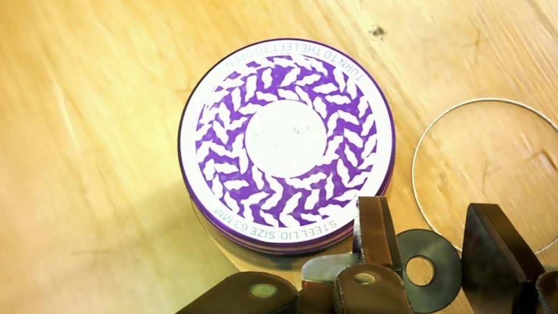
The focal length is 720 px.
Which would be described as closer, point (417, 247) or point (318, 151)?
point (417, 247)

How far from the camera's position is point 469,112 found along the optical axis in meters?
0.349

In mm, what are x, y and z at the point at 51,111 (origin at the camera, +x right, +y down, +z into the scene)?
(-113, -22, 360)

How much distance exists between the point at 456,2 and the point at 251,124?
19.2cm

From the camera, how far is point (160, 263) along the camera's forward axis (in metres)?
0.337

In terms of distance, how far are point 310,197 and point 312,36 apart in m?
0.171

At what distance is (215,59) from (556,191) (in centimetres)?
17.8

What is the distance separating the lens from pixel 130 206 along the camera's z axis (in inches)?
13.58

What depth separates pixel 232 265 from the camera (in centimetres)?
33.5

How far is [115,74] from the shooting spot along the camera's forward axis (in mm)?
363

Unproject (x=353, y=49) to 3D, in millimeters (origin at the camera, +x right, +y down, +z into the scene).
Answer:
(38, -54, 360)

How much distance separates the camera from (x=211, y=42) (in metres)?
0.365

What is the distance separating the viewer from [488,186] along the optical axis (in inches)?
13.33

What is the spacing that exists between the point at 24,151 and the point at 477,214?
0.259 metres

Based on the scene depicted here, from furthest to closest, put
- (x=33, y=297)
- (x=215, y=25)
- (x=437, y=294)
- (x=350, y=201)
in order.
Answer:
(x=215, y=25) → (x=33, y=297) → (x=350, y=201) → (x=437, y=294)

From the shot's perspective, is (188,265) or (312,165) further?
(188,265)

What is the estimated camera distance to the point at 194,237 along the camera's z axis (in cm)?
33.9
